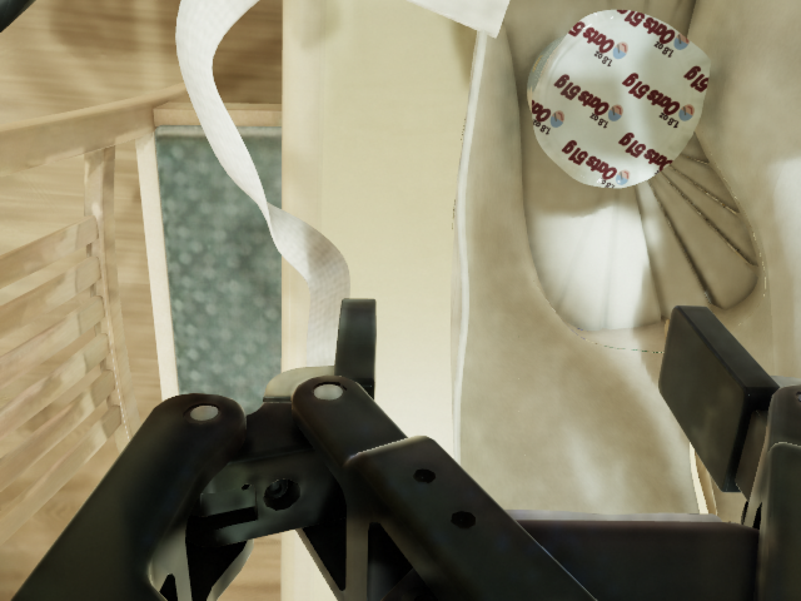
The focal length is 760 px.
> How far must the end effector travel sideways and vertically to aim directly at point (683,440) (inches)?
6in right, then 7in down.
> distance left right from fingers to the cup @ (648,109) (inches)?
5in right.
> Project the fingertip-to-cup @ (648,109) vector onto the approach axis: how long is it (inches)?
11in.
> Is point (288,185) on the gripper's right or left side?
Left.
> Please tell me how far I should go up or down in the gripper's own frame to center on point (489,396). (in inches)
4in down.
> How far away from the viewer does point (489,396) sit (inches)?
13in.
> depth of point (288,185)
(in inches)
21in.
> How far in the gripper's pointing direction does point (683,440) lie beyond the fingertips (inches)?
8in.
